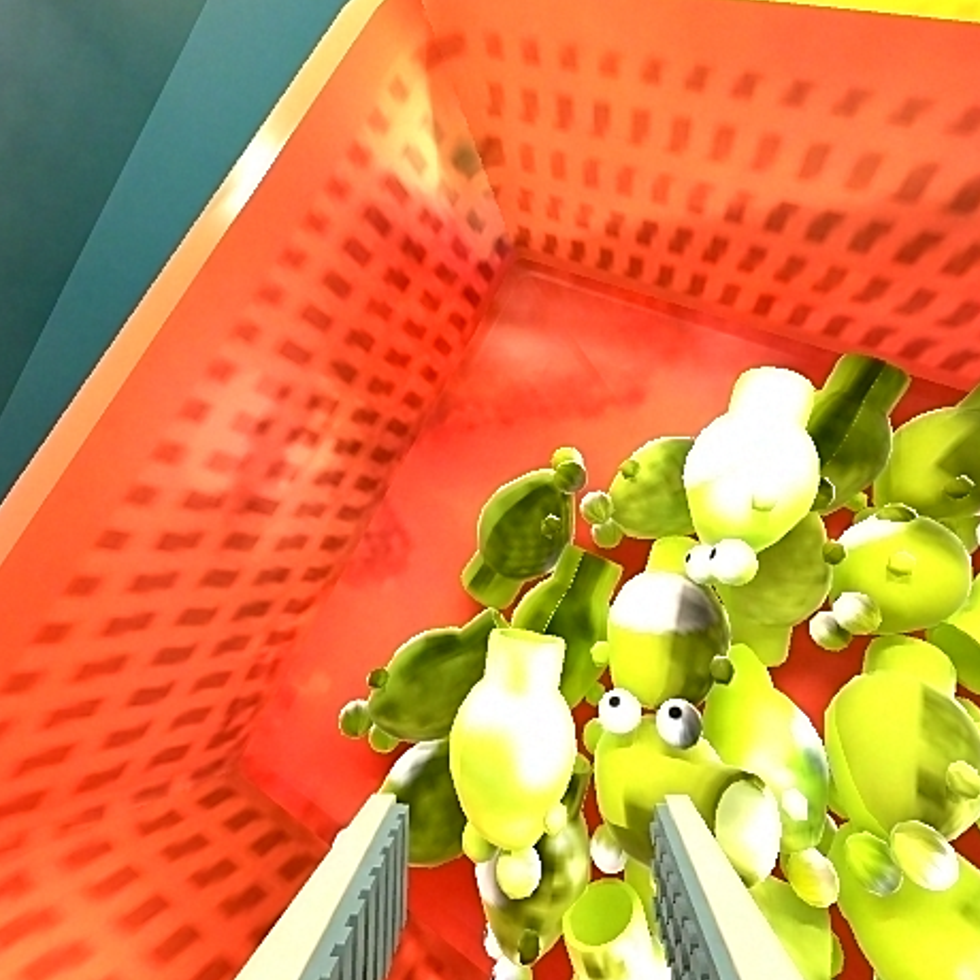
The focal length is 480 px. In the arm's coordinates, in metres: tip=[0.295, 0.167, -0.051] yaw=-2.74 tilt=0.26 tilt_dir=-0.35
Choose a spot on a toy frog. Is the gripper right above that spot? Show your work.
Toy frog: pixel (885, 742)
Where the gripper would land: (556, 793)
Error right in the image: about 0.073 m
Error up in the image: about 0.014 m
Image right, in the arm's axes = (cos(yaw), sin(yaw)) = (cos(-2.74), sin(-2.74)) = (-0.920, -0.391)
Image up, in the arm's axes = (-sin(yaw), cos(yaw)) = (0.391, -0.920)
Move = error right * image right + error up * image up = 0.073 * (-0.920, -0.391) + 0.014 * (0.391, -0.920) = (-0.062, -0.041) m
Target = tip + move = (0.295, 0.167) + (-0.062, -0.041) = (0.233, 0.126) m
Length of the move = sqrt((-0.062)^2 + (-0.041)^2) = 0.074 m
Lined up (within 0.02 m)? 0.074 >= 0.02, so no
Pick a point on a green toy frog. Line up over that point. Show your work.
Green toy frog: pixel (488, 740)
Where the gripper would land: (556, 793)
Error right in the image: about -0.014 m
Error up in the image: about 0.013 m
Image right, in the arm's axes = (cos(yaw), sin(yaw)) = (cos(-2.74), sin(-2.74)) = (-0.920, -0.391)
Image up, in the arm's axes = (-sin(yaw), cos(yaw)) = (0.391, -0.920)
Move = error right * image right + error up * image up = -0.014 * (-0.920, -0.391) + 0.013 * (0.391, -0.920) = (0.018, -0.006) m
Target = tip + move = (0.295, 0.167) + (0.018, -0.006) = (0.313, 0.161) m
Length of the move = sqrt(0.018^2 + (-0.006)^2) = 0.019 m
Lined up already (within 0.02 m)? 0.019 < 0.02, so yes
